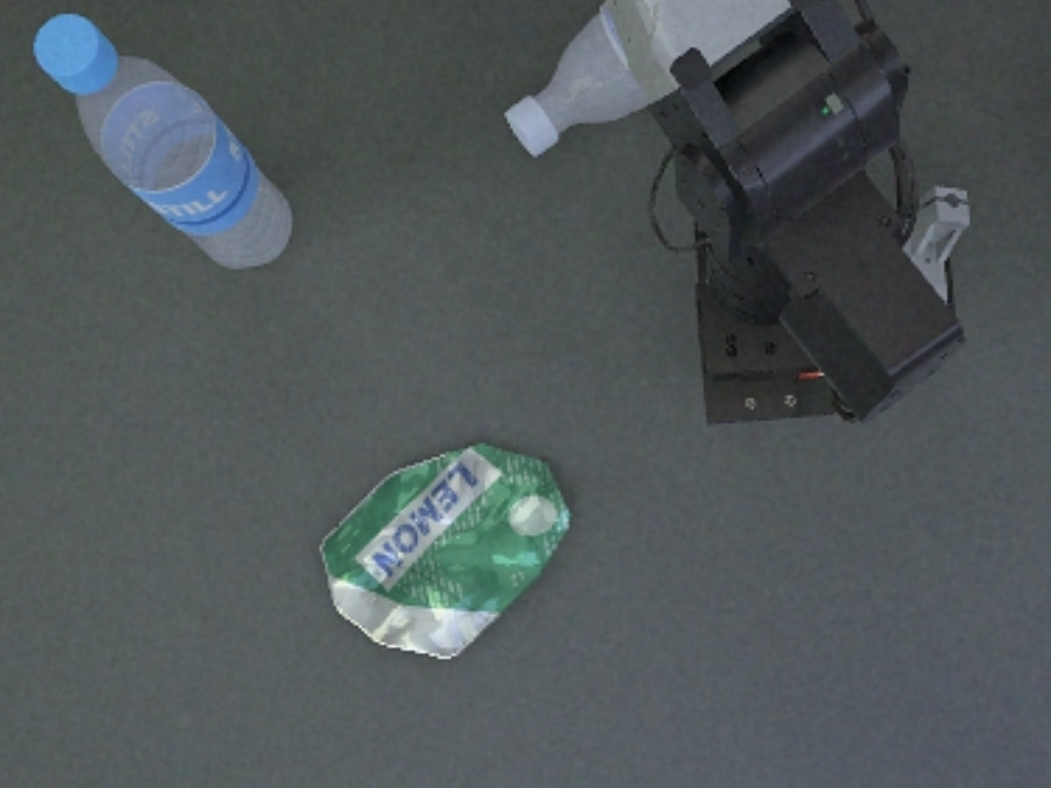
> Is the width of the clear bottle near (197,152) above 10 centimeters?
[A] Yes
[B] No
[B]
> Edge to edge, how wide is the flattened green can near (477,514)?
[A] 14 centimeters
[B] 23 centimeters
[A]
